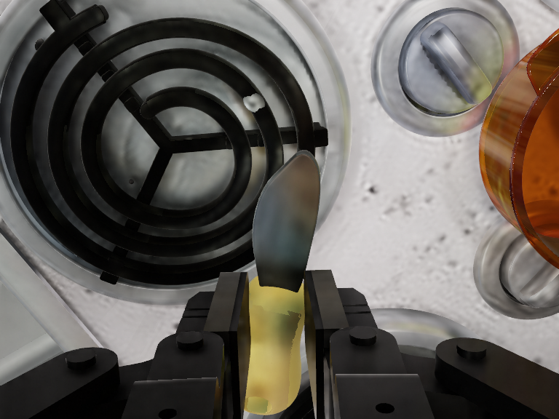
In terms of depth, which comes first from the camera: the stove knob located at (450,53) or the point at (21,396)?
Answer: point at (21,396)
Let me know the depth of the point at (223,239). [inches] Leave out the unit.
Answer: 8.8
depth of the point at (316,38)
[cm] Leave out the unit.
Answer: 20.8
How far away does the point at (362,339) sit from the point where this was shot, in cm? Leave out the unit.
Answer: 10.9
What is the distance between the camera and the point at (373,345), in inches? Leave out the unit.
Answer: 4.3
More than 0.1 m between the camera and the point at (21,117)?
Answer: yes
